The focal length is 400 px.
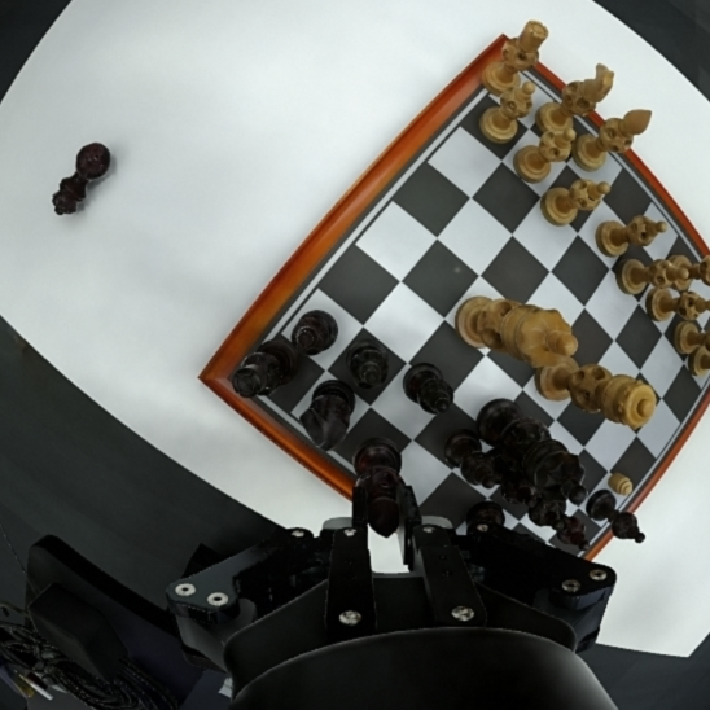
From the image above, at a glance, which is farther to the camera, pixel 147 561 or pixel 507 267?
pixel 147 561

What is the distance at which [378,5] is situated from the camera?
251 millimetres

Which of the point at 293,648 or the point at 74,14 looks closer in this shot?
the point at 293,648

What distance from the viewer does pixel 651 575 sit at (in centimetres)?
31.6

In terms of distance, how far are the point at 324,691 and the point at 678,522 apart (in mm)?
461

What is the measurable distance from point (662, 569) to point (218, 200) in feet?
1.900

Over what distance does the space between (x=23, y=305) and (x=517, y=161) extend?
0.440 metres

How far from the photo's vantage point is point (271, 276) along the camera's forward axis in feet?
0.926

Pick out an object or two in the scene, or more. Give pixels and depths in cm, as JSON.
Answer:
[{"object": "power brick", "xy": [91, 647], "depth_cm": 22.9}, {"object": "light wooden pawn", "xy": [552, 150], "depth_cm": 20.6}]

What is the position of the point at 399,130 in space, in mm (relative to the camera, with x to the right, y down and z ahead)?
(33, -168, 267)

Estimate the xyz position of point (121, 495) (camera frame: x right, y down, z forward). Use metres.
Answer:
(-0.755, 0.462, 1.098)

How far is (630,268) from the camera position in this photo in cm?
24.8

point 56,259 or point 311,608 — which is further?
point 56,259

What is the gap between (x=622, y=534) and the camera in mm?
235

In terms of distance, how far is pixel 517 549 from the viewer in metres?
0.112

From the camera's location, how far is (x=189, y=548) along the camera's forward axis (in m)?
1.115

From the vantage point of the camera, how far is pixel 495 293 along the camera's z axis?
0.864 ft

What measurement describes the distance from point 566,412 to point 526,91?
0.225m
